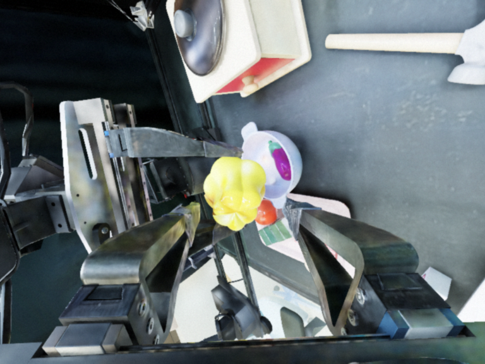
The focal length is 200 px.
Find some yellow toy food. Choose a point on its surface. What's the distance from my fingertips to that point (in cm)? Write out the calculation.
Where the fingertips would meet: at (241, 204), depth ≈ 14.8 cm
Yellow toy food: at (242, 219), depth ≈ 13.9 cm
Ahead = object depth − fingertip depth = 13.9 − 14.8 = -0.9 cm
Right of the fingertips ≈ 0.1 cm
Down from the fingertips ≈ 1.0 cm
Straight-line distance = √(ahead² + right² + down²) = √((-0.9)² + 0.1² + 1.0²) = 1.3 cm
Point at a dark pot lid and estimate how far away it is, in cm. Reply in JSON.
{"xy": [203, 50], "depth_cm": 25.5}
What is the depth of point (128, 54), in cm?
55.5
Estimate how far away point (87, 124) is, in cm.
15.1
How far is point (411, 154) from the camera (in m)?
0.236
